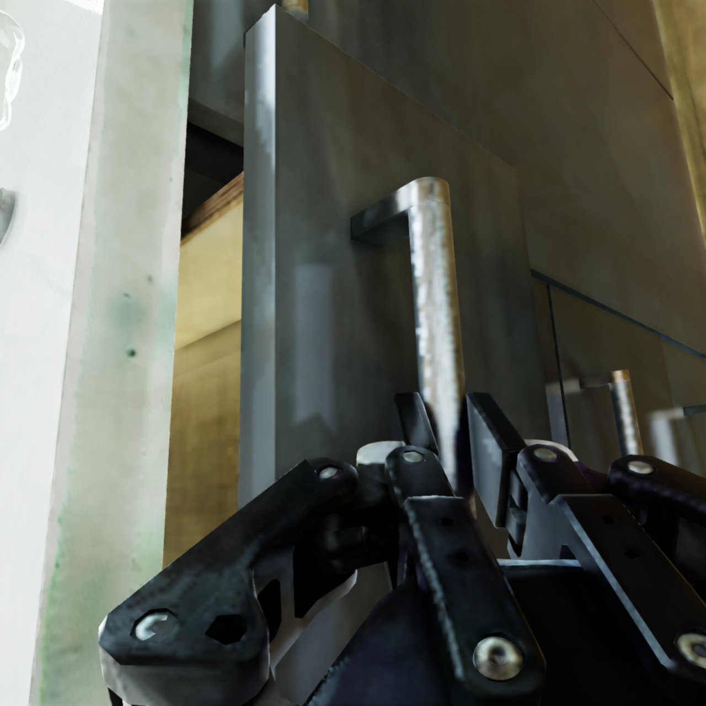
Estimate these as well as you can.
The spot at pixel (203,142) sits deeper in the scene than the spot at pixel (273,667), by 17.4 cm.
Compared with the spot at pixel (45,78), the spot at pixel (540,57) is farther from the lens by 27.2 cm.
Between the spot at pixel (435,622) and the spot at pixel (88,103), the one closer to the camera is the spot at pixel (435,622).
